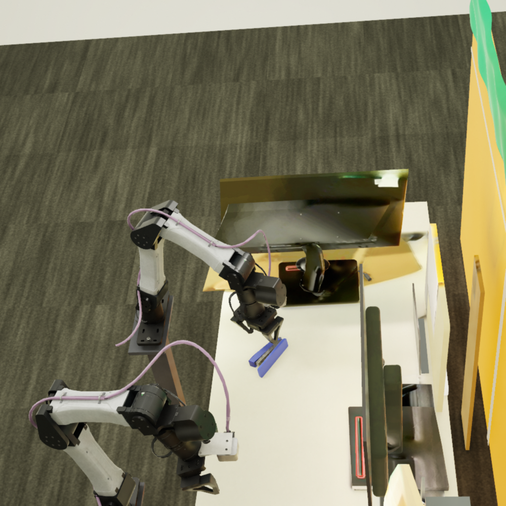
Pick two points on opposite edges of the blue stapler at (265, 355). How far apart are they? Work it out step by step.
Physical size ≈ 10.5 cm
Opposite edges: (257, 366), (281, 337)
Apparent size = √((281 − 257)² + (366 − 337)²) = 38 px
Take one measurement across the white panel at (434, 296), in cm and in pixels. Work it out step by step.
Physical size ≈ 42.6 cm
Opposite edges: (428, 230), (445, 395)
Apparent size = √((445 − 428)² + (395 − 230)²) = 166 px
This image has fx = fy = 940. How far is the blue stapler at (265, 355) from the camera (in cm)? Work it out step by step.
Depth = focal length × physical size / apparent size = 940 × 10.5 / 38 = 259.7 cm
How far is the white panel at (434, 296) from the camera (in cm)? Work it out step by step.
Depth = focal length × physical size / apparent size = 940 × 42.6 / 166 = 241.2 cm
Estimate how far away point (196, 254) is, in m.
2.33
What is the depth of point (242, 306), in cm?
238.5
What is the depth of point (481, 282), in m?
2.61
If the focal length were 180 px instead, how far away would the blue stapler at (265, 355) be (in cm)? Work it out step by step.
Depth = focal length × physical size / apparent size = 180 × 10.5 / 38 = 49.7 cm
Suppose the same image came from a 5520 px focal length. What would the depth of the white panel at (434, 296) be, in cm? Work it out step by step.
Depth = focal length × physical size / apparent size = 5520 × 42.6 / 166 = 1416.6 cm
